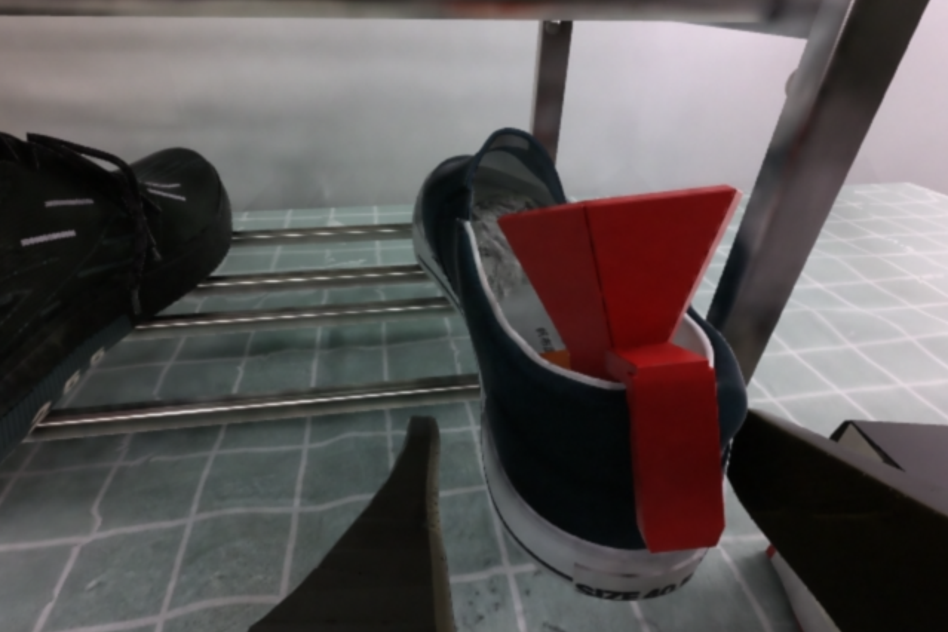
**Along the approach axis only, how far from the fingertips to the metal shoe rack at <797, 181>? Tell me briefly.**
Around 26 mm to go.

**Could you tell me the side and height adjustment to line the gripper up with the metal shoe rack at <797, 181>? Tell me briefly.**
About 63 mm to the right and 61 mm up.

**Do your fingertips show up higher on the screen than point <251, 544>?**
Yes.

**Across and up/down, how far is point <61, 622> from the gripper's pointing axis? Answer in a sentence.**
The alignment correction needed for point <61, 622> in the gripper frame is 183 mm to the left and 109 mm down.

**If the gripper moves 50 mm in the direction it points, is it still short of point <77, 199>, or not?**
yes

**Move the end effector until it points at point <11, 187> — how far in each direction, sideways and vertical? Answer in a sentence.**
You'd go 181 mm to the left and 56 mm up.

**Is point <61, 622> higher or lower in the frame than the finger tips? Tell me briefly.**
In the frame, point <61, 622> appears lower than the finger tips.

